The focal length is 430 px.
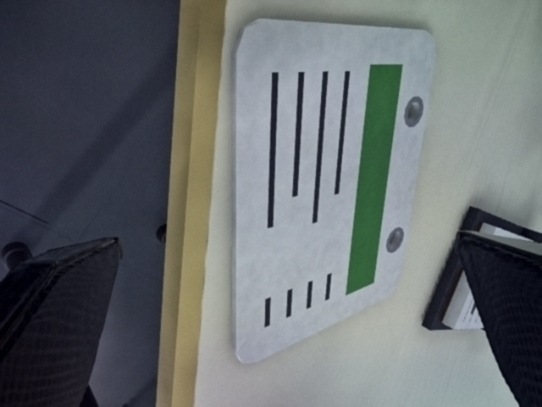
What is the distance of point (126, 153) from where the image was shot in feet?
2.97

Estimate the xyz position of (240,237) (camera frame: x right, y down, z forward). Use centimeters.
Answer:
(-0.9, 1.1, 13.4)

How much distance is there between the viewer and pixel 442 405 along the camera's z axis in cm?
29.7

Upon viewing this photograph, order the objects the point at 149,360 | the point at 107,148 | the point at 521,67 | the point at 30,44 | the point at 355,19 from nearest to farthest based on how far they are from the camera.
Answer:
the point at 355,19 < the point at 521,67 < the point at 30,44 < the point at 107,148 < the point at 149,360

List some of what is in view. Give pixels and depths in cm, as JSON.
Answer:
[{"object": "white rectangular card", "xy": [338, 175], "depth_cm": 15.3}, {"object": "holder", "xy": [434, 324], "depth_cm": 23.0}]

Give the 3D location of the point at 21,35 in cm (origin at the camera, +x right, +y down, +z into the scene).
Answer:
(-42.9, -28.9, 73.3)

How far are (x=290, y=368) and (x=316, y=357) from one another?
1.5cm

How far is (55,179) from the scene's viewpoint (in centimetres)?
83.6

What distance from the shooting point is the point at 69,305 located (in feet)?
0.25

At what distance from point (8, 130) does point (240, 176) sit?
0.80m

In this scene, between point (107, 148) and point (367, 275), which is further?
point (107, 148)

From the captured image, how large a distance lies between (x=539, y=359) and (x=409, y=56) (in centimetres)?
11.7

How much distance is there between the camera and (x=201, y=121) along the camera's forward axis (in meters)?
0.12

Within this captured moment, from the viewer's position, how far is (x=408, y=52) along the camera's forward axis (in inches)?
6.12

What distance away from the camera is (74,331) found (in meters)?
0.08

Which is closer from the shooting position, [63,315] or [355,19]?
[63,315]

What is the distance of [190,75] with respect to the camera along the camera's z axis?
0.381 feet

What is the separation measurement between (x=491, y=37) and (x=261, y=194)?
13.9 centimetres
